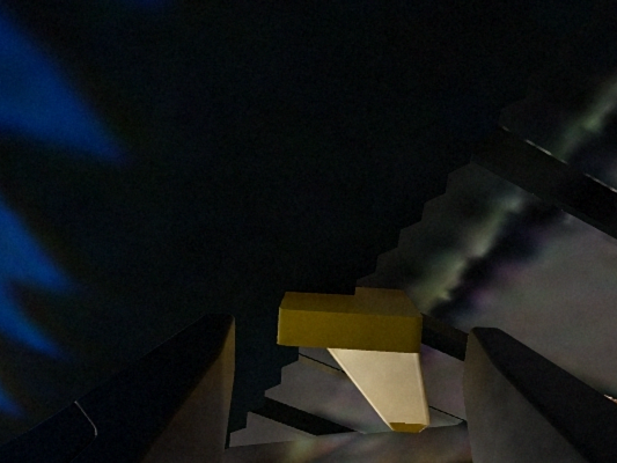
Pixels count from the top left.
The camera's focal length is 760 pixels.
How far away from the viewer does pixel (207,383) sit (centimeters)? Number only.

9.0

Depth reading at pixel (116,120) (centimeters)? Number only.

10.6

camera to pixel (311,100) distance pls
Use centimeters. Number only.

9.9

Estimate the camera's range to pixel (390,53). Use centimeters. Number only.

9.4

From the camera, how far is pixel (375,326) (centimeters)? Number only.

10.5

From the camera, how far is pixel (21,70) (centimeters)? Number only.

10.5

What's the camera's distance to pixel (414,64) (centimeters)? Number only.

9.5

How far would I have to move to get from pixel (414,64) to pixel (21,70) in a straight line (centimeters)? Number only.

5.4

